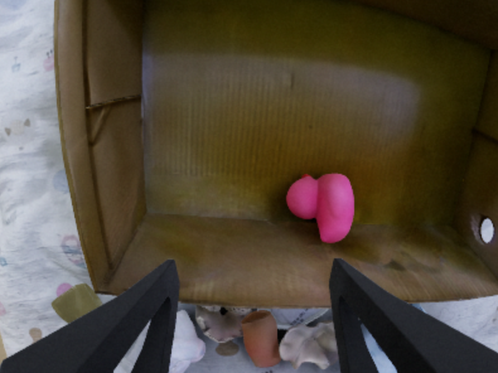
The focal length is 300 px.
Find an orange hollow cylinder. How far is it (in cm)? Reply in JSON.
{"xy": [261, 340], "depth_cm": 22.4}
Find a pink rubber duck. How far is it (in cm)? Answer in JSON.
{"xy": [301, 198], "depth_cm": 19.8}
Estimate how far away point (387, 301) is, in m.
0.072
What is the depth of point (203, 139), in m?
0.211
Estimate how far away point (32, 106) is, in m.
0.205
